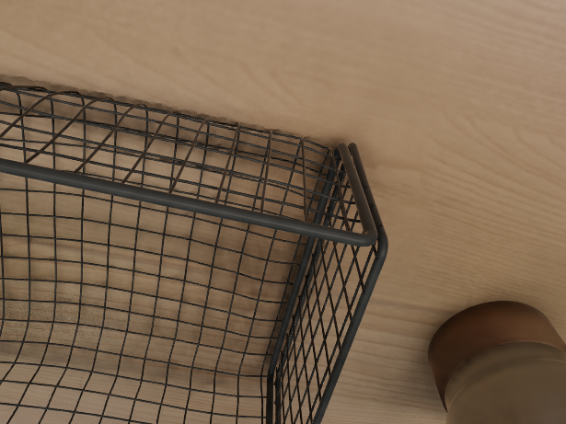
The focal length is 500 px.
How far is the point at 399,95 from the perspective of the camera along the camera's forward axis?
20.5 cm

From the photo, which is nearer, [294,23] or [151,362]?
[294,23]

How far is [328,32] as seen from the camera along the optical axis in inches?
7.58

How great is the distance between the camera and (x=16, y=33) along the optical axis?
7.53 inches

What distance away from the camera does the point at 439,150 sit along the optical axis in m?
0.217

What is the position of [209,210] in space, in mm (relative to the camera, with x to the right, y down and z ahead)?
(-20, 0, 132)

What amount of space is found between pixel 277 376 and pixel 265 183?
147mm

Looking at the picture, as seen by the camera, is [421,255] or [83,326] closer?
[421,255]

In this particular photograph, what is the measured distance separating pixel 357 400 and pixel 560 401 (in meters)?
0.124

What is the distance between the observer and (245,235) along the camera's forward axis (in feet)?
0.782

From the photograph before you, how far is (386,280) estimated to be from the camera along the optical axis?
0.252 metres

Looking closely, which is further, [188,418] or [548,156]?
[188,418]

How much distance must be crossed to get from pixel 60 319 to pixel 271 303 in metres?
0.114

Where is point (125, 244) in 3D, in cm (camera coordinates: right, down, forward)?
(-7.7, 1.6, 24.0)

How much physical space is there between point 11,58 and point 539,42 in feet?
0.680

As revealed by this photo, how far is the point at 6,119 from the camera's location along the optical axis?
208mm

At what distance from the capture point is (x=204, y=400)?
297 millimetres
